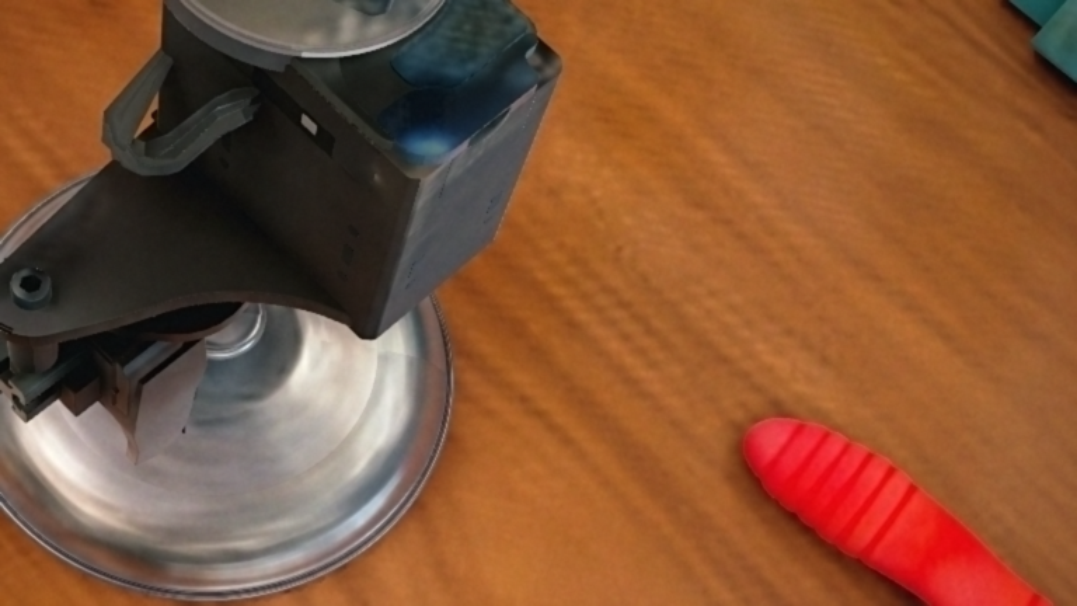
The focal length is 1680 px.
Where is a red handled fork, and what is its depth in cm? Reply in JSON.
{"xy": [870, 500], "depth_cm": 32.7}
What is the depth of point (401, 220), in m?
0.21
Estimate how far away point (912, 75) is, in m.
0.40
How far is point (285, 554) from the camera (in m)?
0.30
